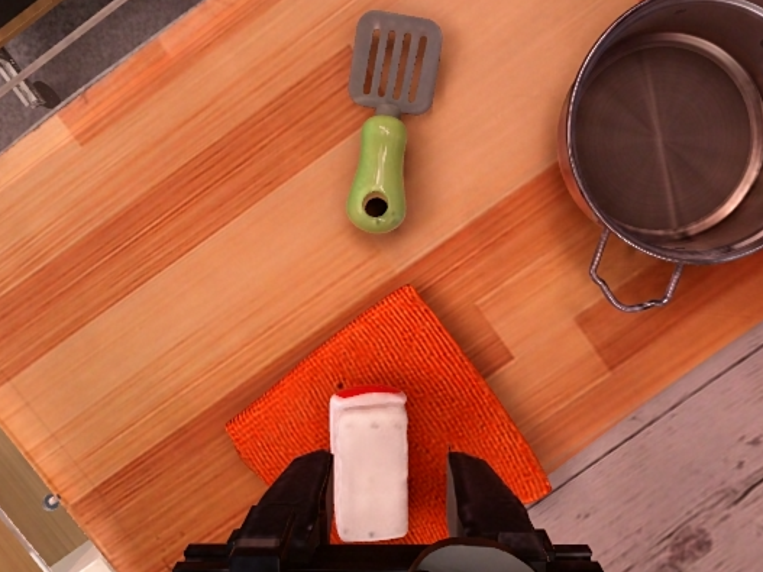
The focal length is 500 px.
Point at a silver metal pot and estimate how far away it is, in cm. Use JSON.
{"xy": [686, 116], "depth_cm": 20.7}
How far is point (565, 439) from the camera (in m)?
0.220
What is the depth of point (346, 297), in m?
0.214
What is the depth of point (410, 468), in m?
0.209
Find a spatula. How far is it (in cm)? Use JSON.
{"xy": [387, 144], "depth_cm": 19.3}
